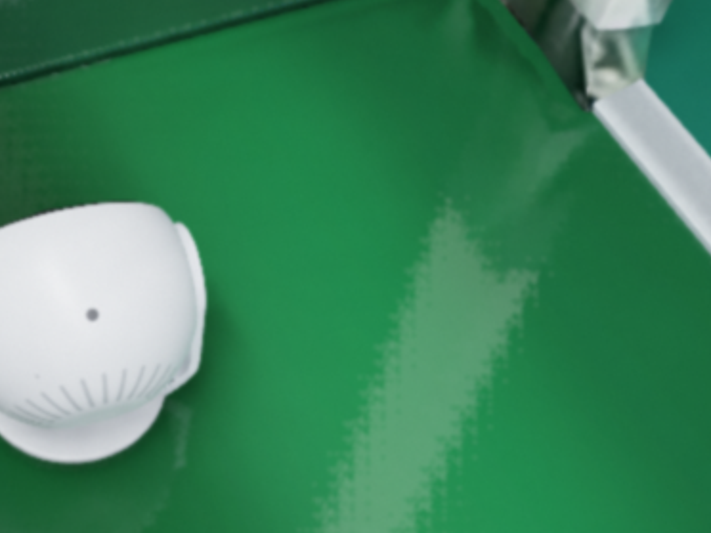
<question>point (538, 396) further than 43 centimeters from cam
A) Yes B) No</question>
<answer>A</answer>
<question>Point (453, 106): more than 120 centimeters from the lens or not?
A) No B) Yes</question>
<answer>A</answer>
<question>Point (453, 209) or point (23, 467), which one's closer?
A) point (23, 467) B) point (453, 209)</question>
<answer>A</answer>
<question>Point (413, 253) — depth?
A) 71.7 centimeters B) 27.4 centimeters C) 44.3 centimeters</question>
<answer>A</answer>
